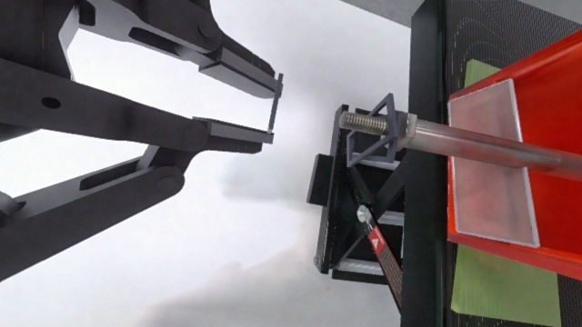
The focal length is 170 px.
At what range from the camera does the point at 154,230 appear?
0.345m

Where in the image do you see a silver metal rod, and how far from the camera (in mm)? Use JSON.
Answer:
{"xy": [525, 153], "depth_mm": 77}

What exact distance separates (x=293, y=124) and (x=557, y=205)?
0.375m

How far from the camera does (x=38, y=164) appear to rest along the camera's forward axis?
0.333 metres

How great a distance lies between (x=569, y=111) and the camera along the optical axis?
11.6cm

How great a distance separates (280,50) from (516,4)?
392 millimetres

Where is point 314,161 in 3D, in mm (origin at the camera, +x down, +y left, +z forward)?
(-6, -56, 412)

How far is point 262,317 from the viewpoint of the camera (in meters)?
0.351

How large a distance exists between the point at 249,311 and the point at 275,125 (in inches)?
15.83

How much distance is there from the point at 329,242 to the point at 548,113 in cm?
31.8

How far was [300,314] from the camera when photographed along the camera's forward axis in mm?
362

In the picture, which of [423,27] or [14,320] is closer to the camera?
[423,27]

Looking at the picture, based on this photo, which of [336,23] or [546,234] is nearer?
[546,234]

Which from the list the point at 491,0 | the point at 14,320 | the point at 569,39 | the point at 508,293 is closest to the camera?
the point at 569,39

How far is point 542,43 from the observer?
18.3cm

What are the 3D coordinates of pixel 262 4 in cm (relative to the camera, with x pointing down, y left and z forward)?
(-42.3, 7.6, 45.1)

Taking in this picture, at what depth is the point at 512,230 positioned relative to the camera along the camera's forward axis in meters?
0.081

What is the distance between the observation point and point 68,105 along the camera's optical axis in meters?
0.039
